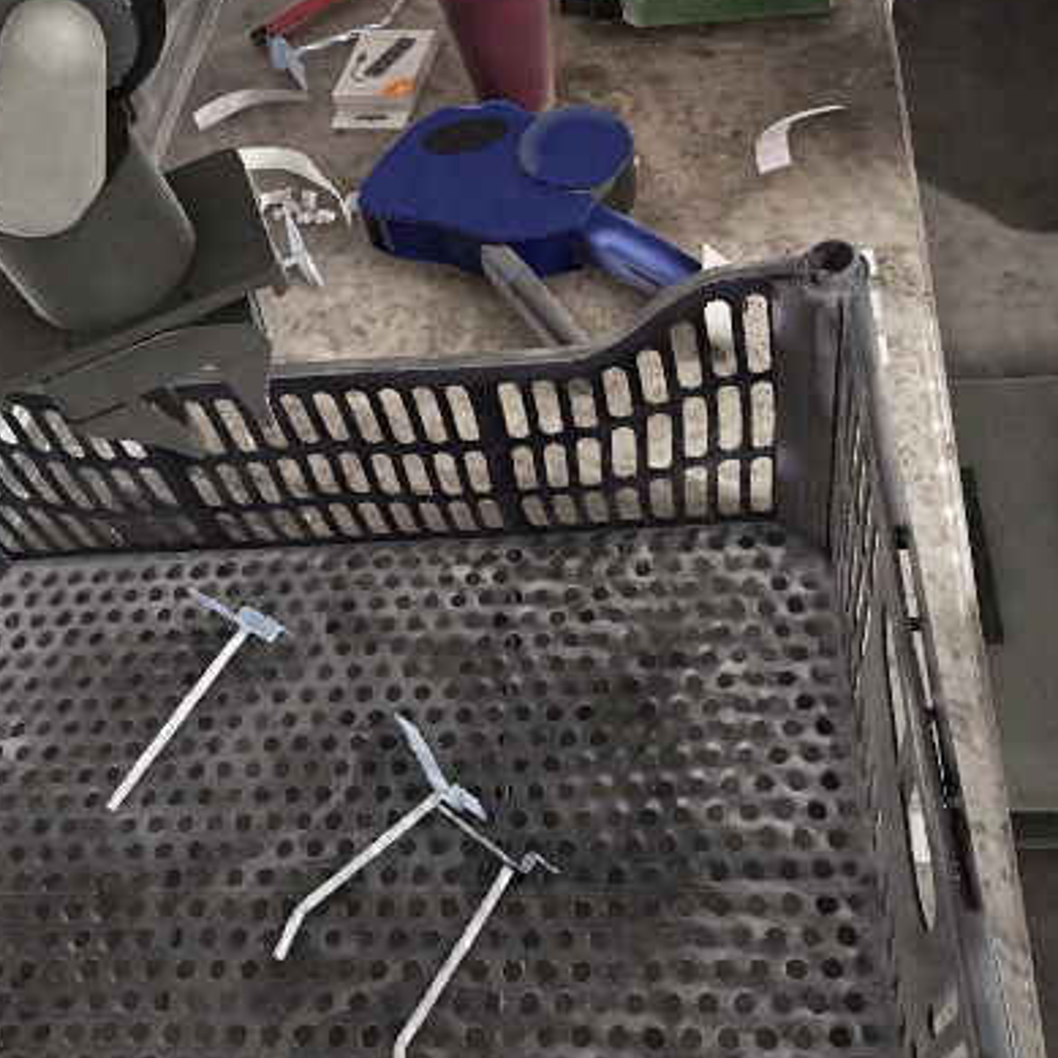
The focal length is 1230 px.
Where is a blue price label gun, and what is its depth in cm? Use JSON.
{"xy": [501, 159], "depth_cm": 77.0}
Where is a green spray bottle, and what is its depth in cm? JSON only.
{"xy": [738, 1], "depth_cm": 88.8}
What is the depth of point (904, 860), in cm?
40.8
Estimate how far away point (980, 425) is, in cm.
129.0
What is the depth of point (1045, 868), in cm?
119.8
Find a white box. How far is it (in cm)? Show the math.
Pixel: (384, 63)
Endpoints: (339, 78), (424, 78)
Size in the image = 424 - 339 = 85 px
Actual size: about 6.3 cm
Distance = focal length * actual size / size in the image = 1230 * 6.3 / 85 = 91.2 cm
